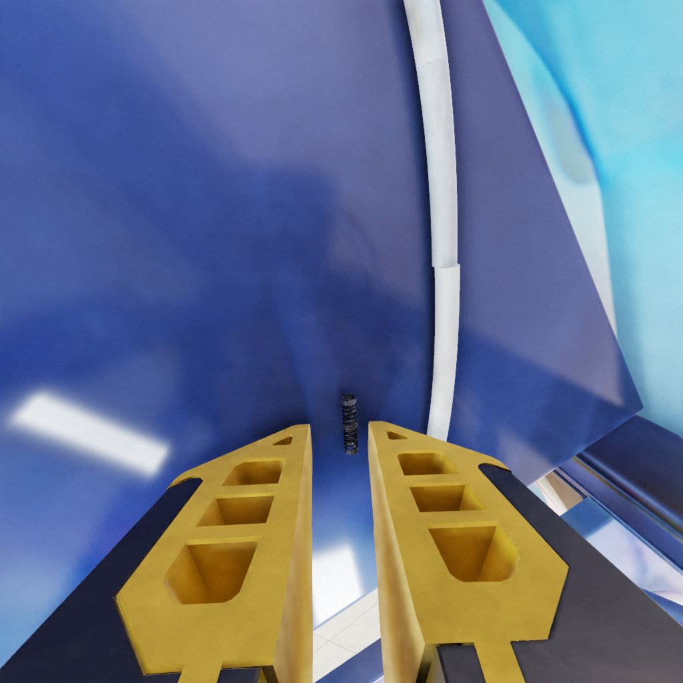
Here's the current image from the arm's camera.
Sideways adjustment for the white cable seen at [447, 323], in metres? 0.029 meters to the right
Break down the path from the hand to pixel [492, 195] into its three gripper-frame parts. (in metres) 0.041 meters to the right, 0.063 meters up, 0.020 meters forward
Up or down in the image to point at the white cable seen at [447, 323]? up
